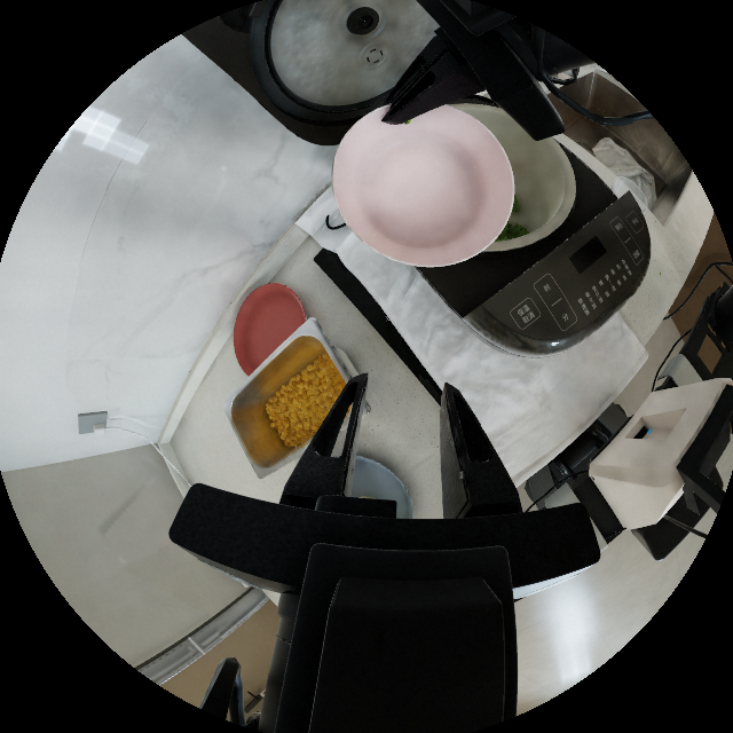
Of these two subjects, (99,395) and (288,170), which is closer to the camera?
(288,170)

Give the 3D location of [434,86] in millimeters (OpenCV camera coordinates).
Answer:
(35, -144, 76)

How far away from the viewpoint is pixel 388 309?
1.366 feet

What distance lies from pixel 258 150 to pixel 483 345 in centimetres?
44.8

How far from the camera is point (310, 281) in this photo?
0.478 m

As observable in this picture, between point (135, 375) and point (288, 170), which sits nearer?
point (288, 170)

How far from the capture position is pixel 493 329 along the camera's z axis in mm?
188

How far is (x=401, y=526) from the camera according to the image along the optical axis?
0.050m

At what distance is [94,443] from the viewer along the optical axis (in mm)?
426

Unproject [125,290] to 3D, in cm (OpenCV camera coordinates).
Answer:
(-39.1, -12.4, 28.5)

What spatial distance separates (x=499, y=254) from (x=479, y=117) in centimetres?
21.7

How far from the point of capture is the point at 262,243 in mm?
436

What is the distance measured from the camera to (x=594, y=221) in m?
0.137

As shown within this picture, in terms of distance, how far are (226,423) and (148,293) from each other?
1.196ft

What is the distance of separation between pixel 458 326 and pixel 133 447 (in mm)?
977

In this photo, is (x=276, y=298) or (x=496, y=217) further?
(x=276, y=298)

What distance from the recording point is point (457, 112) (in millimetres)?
104
